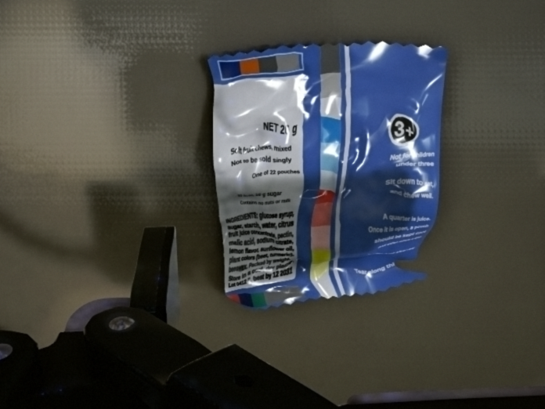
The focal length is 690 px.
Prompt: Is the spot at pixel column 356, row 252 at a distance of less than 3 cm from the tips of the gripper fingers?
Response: No.

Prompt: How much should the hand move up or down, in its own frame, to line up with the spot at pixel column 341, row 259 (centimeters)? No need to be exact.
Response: 3 cm down.

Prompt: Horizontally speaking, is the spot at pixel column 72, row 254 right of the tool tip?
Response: No.

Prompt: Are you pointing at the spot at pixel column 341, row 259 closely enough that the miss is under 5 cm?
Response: Yes.

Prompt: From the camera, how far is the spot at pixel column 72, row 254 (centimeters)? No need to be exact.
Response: About 22 cm.

